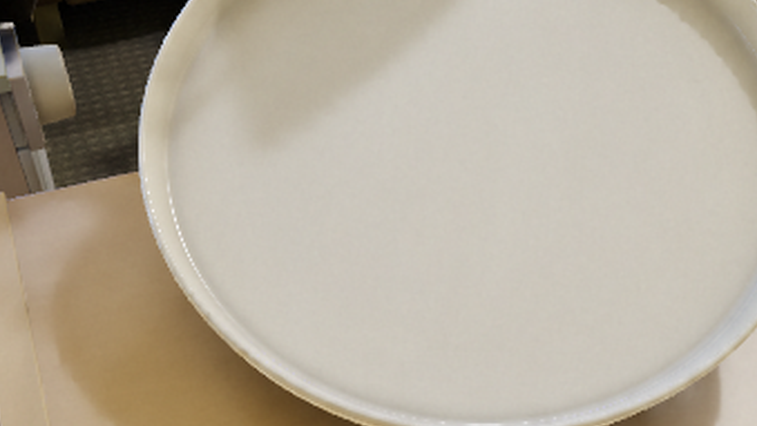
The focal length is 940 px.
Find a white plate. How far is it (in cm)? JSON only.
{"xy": [367, 105], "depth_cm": 39.1}
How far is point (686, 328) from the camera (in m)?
0.345
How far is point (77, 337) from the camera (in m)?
0.386
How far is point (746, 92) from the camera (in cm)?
38.5
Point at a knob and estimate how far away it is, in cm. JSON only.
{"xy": [52, 72], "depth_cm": 76.7}
